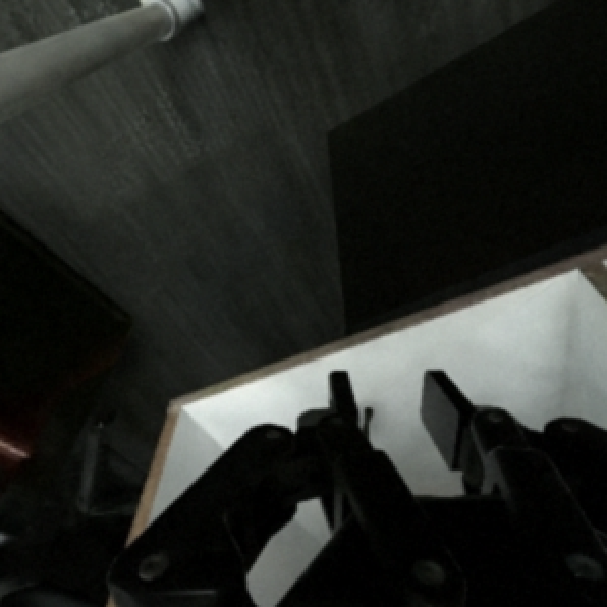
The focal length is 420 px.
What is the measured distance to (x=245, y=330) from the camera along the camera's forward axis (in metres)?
0.977

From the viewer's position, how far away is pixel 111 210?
827mm

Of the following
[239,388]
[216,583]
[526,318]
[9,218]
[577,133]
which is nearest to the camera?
[216,583]

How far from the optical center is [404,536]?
6.8 cm

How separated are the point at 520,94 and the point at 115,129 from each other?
1.948 feet

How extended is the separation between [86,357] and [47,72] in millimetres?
568

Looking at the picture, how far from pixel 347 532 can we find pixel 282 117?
73.7 cm

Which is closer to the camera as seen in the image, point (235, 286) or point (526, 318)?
point (526, 318)

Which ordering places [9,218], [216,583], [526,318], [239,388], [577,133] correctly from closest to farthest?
1. [216,583]
2. [526,318]
3. [239,388]
4. [577,133]
5. [9,218]

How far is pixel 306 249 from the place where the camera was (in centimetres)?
86.3

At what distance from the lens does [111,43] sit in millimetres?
457

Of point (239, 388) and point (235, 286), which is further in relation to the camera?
point (235, 286)

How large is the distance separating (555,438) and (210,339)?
0.929m

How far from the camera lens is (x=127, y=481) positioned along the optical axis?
4.260ft

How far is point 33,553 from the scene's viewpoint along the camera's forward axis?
3.428 feet

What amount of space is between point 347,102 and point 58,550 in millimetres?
1252

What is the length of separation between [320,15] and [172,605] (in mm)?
745

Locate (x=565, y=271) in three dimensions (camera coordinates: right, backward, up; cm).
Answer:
(15.5, -25.7, 1.5)

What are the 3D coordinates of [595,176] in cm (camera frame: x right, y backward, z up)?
(20.6, -31.9, 8.4)

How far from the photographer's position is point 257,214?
82.6 cm

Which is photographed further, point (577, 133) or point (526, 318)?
point (577, 133)

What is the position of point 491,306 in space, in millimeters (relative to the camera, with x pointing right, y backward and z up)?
(119, -271, -6)

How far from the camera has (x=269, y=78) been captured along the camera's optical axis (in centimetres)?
71.0
